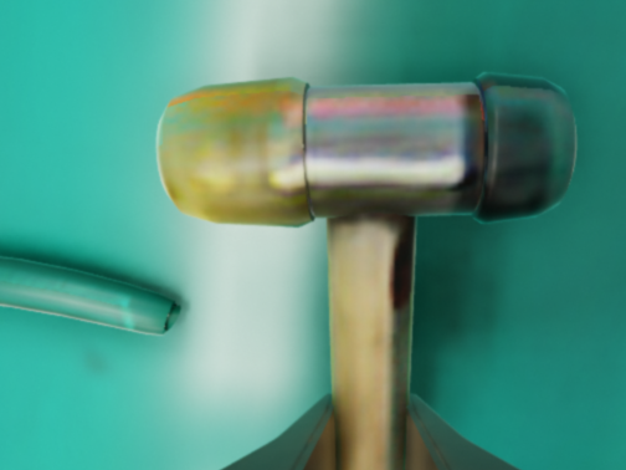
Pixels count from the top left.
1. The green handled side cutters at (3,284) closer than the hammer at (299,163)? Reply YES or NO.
NO
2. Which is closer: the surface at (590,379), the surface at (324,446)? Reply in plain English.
The surface at (324,446), it seems.
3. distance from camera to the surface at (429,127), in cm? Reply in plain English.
Approximately 8.1 cm.
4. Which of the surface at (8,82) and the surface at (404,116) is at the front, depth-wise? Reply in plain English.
The nearer one is the surface at (404,116).
